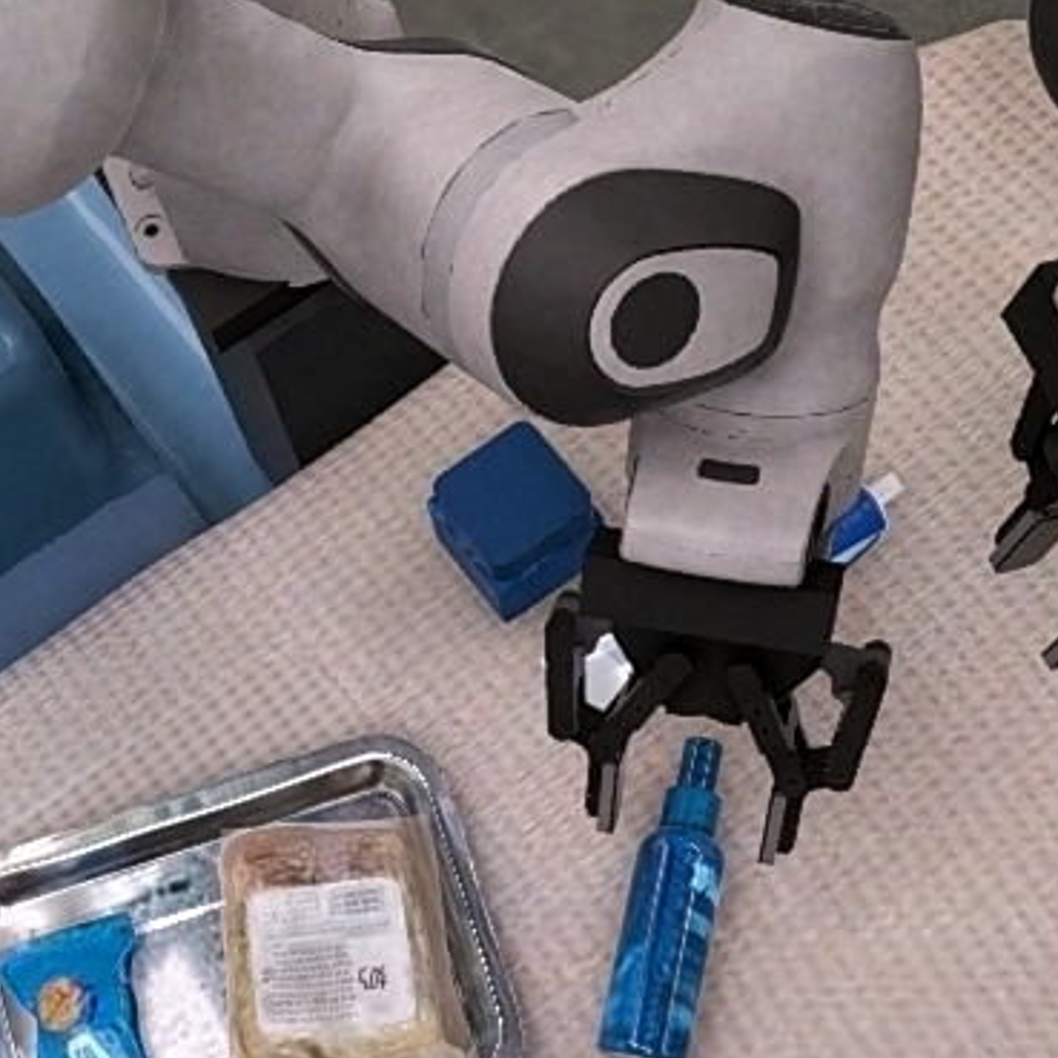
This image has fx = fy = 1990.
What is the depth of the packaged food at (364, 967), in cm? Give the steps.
Physical size ≈ 10.3 cm
Edges: (226, 978), (449, 961)
Size in the image = √((449 - 226)² + (978 - 961)²) = 224 px
Distance = focal length × physical size / size in the image = 1990 × 10.3 / 224 = 91.5 cm
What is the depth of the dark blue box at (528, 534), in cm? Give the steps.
Physical size ≈ 8.3 cm
Edges: (467, 453), (565, 584)
Size in the image = √((565 - 467)² + (584 - 453)²) = 164 px
Distance = focal length × physical size / size in the image = 1990 × 8.3 / 164 = 100.7 cm
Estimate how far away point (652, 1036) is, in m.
0.867
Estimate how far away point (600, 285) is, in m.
0.617
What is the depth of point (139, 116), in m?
0.637
